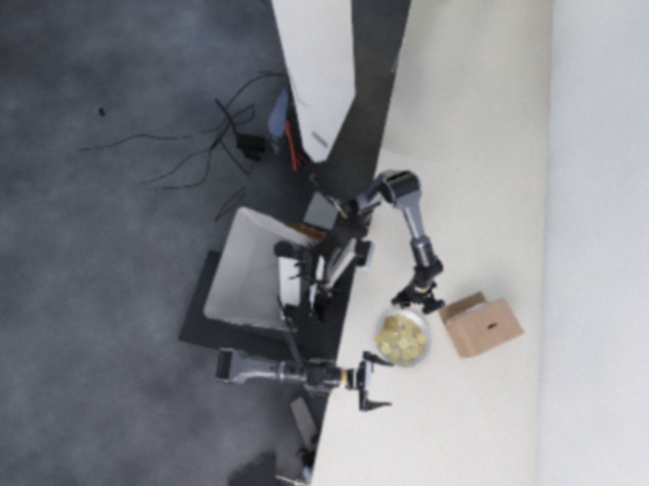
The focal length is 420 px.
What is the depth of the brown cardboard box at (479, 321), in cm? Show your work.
Physical span ≈ 22.2 cm
Edges: (449, 337), (509, 307)
Span in the image = √((509 − 449)² + (337 − 307)²) = 67 px
Depth = focal length × physical span ÷ span in the image = 420 × 22.2 ÷ 67 = 139.2 cm
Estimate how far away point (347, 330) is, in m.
1.46
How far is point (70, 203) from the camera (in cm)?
231.2
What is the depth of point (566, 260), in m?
1.48
